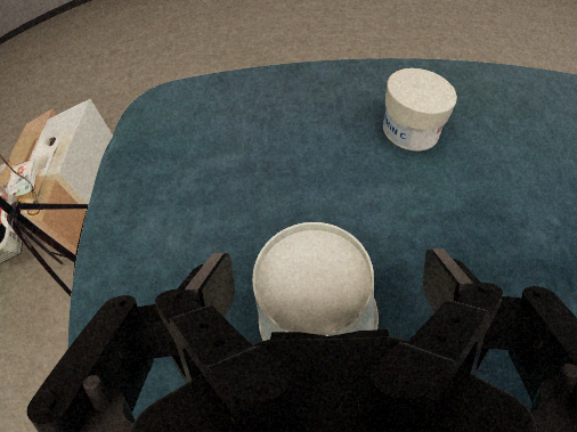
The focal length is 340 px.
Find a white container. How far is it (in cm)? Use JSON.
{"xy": [399, 133], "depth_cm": 25.8}
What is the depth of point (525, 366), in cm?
9.1
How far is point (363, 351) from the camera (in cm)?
7.8
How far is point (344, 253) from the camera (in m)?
0.160
